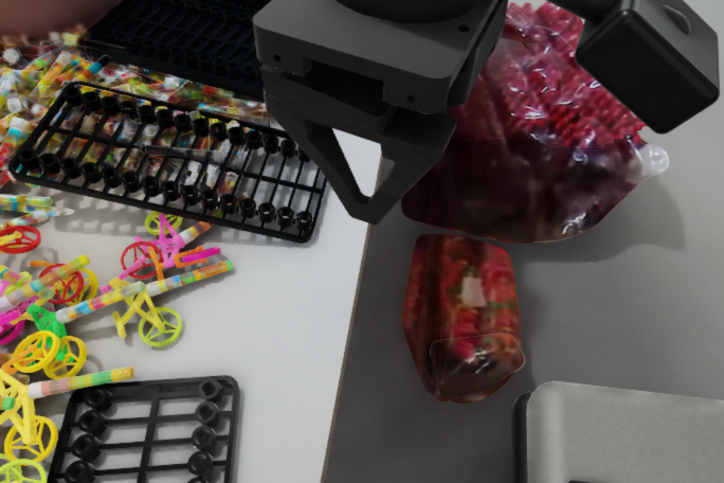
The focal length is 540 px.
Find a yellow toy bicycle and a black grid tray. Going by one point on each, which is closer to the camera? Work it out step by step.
Yellow toy bicycle: at (41, 469), depth: about 31.1 cm
Black grid tray: at (91, 173), depth: about 40.5 cm
Compare the depths: 31.1 < 40.5
Closer to the camera: yellow toy bicycle
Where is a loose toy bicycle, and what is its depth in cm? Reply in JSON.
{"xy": [189, 235], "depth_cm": 41.3}
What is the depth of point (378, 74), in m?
0.16
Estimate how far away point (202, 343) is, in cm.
37.5
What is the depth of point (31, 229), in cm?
40.4
